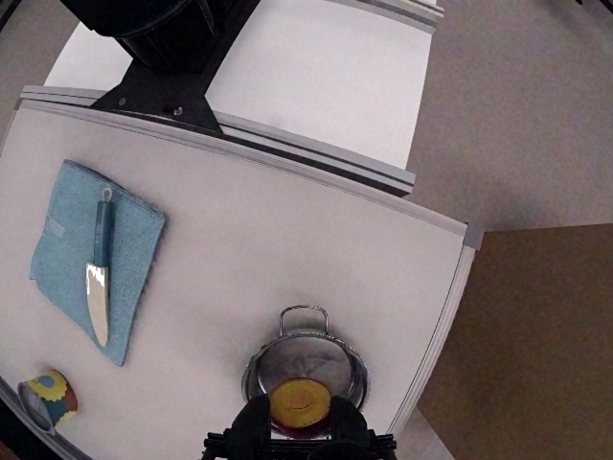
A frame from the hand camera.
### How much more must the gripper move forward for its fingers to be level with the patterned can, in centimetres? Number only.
2.6

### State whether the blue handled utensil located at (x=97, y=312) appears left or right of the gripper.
left

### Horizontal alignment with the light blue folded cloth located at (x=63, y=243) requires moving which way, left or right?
left

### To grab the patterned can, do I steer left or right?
left

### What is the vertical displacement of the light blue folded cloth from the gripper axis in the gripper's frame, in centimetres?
10.2 up

